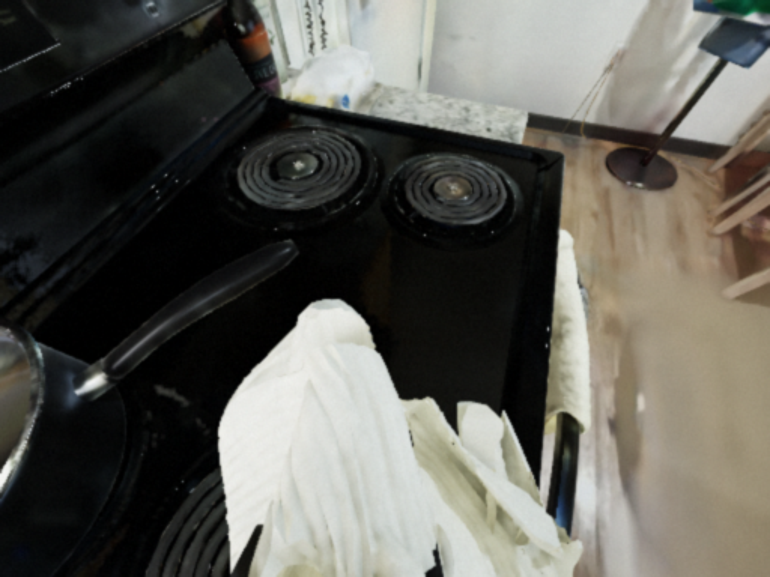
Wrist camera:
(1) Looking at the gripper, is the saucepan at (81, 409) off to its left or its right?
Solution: Left
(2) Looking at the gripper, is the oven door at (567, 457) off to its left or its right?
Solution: Right
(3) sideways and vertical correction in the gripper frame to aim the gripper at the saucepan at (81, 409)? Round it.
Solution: 21 cm left and 1 cm down
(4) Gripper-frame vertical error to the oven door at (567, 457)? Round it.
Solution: 10 cm down
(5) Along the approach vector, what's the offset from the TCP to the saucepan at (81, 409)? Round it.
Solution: ~12 cm
